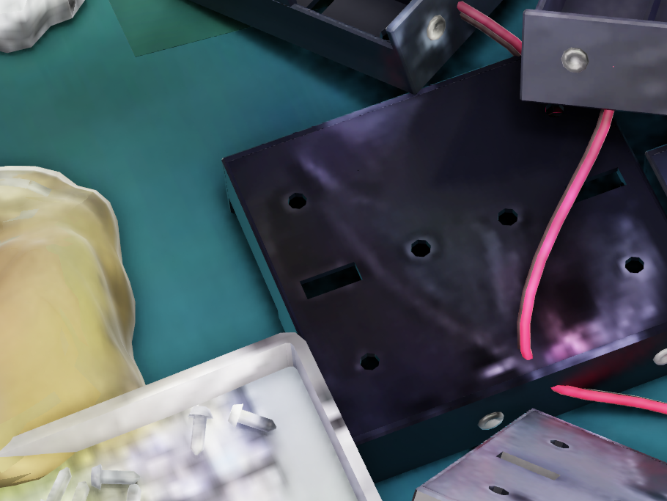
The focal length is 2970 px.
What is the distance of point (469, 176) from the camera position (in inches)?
18.97

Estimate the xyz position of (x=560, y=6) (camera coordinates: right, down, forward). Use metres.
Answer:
(0.038, -0.041, 0.499)

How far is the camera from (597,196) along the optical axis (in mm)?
479

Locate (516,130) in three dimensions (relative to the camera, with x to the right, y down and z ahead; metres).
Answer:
(0.030, -0.020, 0.486)

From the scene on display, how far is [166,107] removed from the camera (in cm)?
51.2

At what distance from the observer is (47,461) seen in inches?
17.88

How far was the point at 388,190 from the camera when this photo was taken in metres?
0.481

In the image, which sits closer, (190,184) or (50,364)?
(50,364)

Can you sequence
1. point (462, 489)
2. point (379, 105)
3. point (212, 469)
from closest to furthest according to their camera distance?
point (462, 489)
point (212, 469)
point (379, 105)

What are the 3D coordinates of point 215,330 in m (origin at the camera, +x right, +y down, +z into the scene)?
(-0.019, 0.013, 0.488)

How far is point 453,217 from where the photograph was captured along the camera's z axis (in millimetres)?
478

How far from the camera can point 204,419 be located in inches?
17.91

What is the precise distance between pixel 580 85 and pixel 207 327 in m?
0.074

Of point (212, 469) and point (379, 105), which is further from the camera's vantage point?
point (379, 105)

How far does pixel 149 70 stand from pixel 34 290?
6.9cm

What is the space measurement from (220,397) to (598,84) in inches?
3.04

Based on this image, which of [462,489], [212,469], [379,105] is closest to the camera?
[462,489]

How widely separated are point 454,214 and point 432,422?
0.037 meters

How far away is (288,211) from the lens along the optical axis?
18.91 inches

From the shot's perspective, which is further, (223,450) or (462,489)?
(223,450)

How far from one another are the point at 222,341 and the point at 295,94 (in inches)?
1.96

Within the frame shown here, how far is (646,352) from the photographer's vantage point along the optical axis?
0.469 metres

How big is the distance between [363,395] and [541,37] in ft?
0.206
